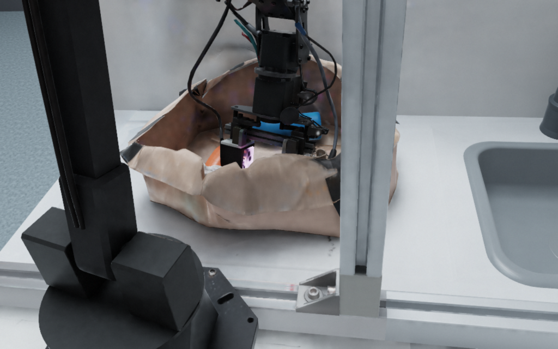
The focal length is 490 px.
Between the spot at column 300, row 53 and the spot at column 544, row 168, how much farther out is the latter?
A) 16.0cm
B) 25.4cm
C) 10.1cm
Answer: C
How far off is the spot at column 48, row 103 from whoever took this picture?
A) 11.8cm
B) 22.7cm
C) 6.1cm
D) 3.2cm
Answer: B
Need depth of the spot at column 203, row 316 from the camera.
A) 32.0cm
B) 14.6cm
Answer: A
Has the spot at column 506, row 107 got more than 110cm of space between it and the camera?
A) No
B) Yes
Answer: A
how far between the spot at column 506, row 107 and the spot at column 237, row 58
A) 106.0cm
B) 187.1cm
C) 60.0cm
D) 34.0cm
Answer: D
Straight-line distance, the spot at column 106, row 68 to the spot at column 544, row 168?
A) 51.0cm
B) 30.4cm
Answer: A
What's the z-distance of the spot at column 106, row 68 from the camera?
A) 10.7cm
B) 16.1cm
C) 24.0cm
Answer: C
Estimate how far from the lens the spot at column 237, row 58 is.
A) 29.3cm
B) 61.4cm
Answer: B
